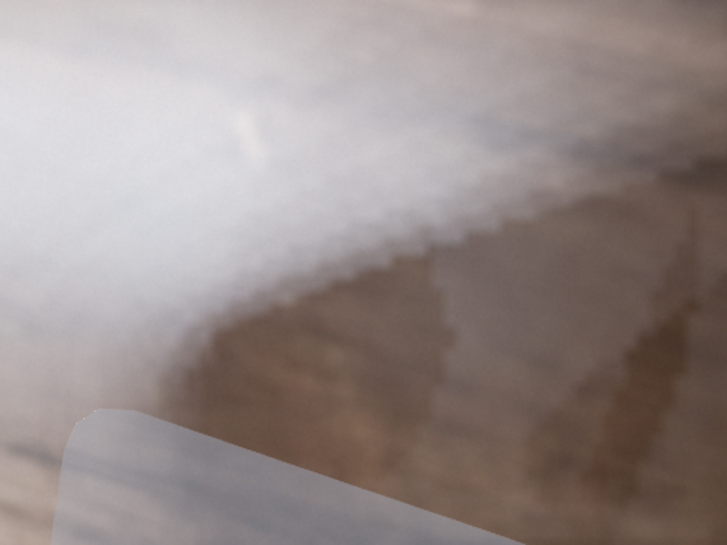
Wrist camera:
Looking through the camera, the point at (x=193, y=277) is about 9.3 centimetres away.
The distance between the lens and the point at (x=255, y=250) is 9.1 centimetres.
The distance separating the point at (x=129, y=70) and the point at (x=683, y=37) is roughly 4.5 centimetres.
